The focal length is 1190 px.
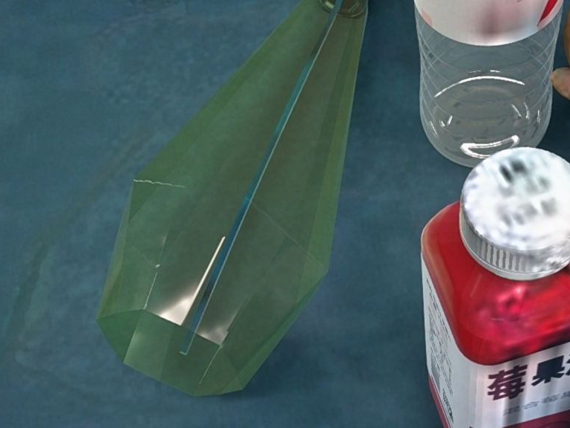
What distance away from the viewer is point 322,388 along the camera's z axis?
21.49 inches

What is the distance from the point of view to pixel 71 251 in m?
0.600

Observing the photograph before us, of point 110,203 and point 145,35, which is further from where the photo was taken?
point 145,35

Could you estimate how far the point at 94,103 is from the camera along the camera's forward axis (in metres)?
0.646

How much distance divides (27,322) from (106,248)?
5.4cm

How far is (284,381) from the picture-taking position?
0.550 m

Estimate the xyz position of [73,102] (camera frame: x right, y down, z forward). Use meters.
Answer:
(-0.116, -0.061, 0.648)

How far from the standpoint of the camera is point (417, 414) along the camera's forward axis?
0.534 m

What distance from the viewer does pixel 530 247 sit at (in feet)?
1.187

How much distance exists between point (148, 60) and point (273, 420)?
224 millimetres

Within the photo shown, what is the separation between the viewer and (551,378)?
424 millimetres

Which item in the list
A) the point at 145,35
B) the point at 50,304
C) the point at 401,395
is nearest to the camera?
the point at 401,395

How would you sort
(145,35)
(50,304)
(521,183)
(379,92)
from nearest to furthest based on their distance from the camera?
(521,183) → (50,304) → (379,92) → (145,35)

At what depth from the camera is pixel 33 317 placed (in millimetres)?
584

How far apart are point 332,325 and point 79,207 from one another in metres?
0.150

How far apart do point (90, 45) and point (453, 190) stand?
0.736ft

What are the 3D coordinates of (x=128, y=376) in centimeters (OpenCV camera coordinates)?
(-7.4, 7.7, 56.1)

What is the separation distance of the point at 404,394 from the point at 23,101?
0.271 meters

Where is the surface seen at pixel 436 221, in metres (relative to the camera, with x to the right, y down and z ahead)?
(0.053, 0.003, 0.412)

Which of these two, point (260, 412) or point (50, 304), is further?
point (50, 304)

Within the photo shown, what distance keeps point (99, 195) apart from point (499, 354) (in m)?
0.283

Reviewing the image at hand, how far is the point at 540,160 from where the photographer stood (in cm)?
37.7

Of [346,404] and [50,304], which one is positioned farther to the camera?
[50,304]
